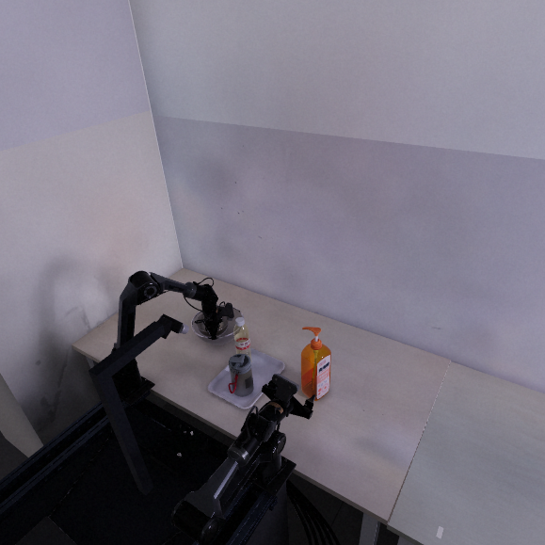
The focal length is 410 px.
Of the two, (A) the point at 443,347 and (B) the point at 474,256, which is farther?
(A) the point at 443,347

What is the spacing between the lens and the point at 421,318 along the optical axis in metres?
1.531

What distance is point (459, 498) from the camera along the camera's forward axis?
111.3cm

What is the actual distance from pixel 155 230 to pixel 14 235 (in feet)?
2.131

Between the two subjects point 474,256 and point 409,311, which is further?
point 409,311

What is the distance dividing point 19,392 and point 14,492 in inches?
20.38

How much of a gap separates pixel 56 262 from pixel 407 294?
52.79 inches

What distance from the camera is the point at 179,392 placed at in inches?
58.05

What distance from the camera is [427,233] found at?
4.458 feet

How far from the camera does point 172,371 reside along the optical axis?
1567 millimetres

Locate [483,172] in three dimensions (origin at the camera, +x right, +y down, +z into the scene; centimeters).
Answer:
(61.0, -28.7, 117.9)

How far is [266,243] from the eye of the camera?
1.785m

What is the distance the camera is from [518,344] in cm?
136.6

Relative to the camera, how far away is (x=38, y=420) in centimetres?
168.5

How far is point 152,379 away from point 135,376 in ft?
0.415

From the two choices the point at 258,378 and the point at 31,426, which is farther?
the point at 31,426

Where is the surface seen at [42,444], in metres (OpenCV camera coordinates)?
(-0.982, 0.738, 1.739)
